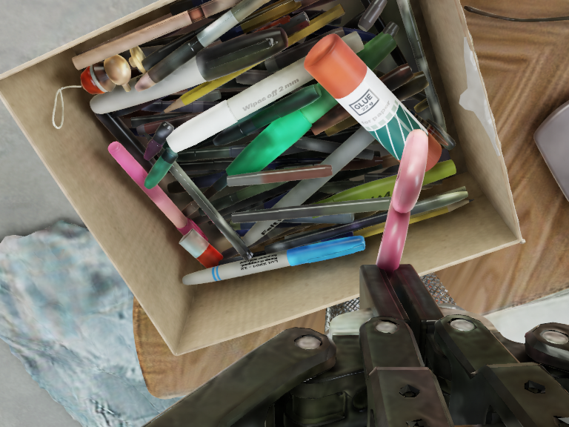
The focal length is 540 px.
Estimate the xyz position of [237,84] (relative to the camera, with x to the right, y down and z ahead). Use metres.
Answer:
(-0.031, -0.086, 0.358)

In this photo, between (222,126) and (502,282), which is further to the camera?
(502,282)

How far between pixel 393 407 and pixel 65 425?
4.505 ft

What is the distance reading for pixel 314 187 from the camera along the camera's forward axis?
1.174 ft

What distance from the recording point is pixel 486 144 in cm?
31.3

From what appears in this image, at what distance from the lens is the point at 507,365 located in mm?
100

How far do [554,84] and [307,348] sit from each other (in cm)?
35.0

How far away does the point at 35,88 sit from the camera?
0.310 meters

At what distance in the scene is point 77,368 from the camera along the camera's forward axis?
112.1cm

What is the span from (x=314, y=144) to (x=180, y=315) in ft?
0.505

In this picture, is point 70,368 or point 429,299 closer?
point 429,299

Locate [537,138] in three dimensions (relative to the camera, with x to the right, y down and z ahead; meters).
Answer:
(0.183, -0.054, 0.390)

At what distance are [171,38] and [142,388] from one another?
950 millimetres

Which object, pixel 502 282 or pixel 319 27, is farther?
pixel 502 282

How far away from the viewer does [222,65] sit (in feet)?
1.007

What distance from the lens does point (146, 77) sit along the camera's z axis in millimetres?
312

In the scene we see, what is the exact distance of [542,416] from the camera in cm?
8.6
